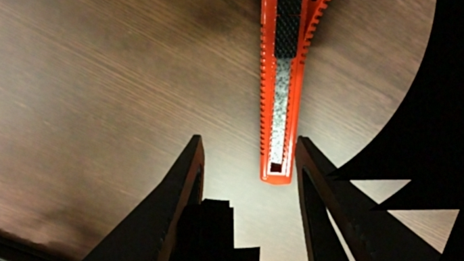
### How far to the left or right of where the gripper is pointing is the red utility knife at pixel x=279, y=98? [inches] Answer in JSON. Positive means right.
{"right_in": 0.8}

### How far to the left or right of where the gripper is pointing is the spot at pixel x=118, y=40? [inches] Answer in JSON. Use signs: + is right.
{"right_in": -3.3}

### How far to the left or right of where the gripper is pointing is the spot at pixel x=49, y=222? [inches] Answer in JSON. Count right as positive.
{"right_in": -7.9}

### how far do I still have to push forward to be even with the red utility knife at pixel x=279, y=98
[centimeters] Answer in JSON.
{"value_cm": 4.5}

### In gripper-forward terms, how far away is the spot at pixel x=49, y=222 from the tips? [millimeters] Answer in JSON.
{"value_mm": 24}

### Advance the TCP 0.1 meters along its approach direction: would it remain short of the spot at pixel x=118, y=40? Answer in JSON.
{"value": false}

